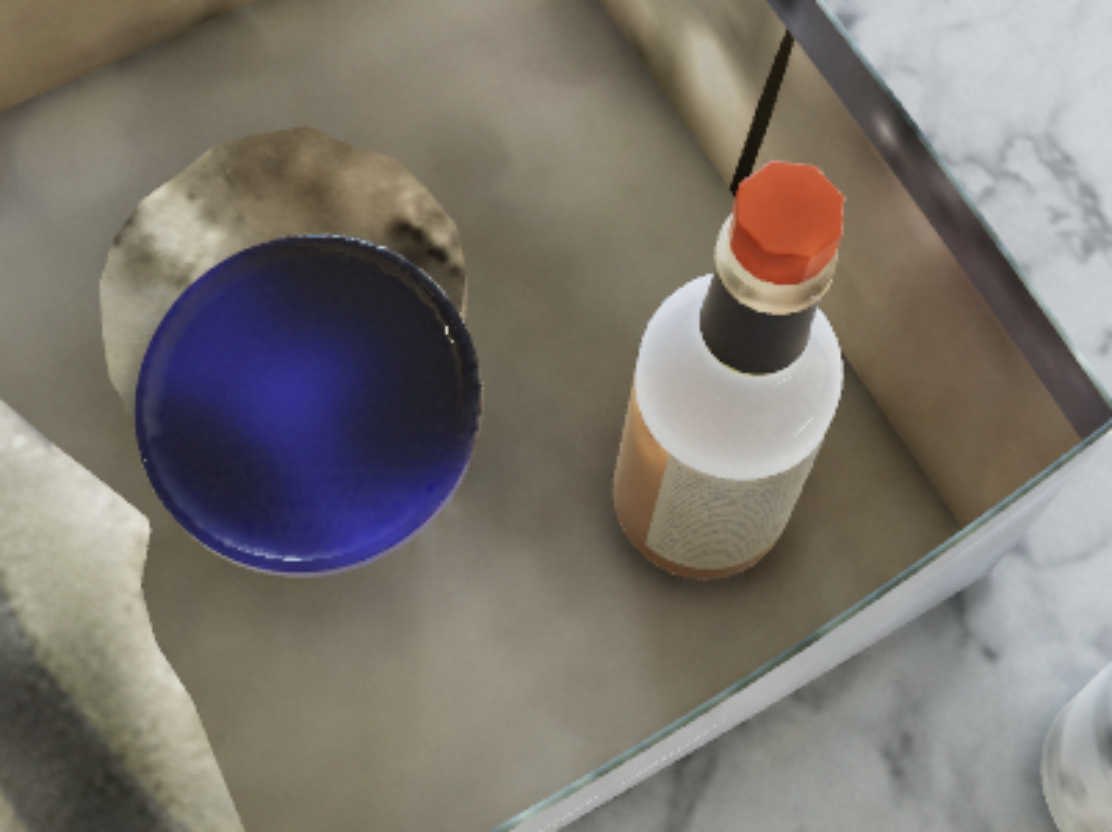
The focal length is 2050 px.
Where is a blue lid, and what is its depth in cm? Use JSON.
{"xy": [253, 424], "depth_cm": 50.7}
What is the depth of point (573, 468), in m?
0.57
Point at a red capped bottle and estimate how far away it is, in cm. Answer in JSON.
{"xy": [764, 366], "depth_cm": 45.5}
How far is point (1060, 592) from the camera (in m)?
0.56
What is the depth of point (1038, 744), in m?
0.54
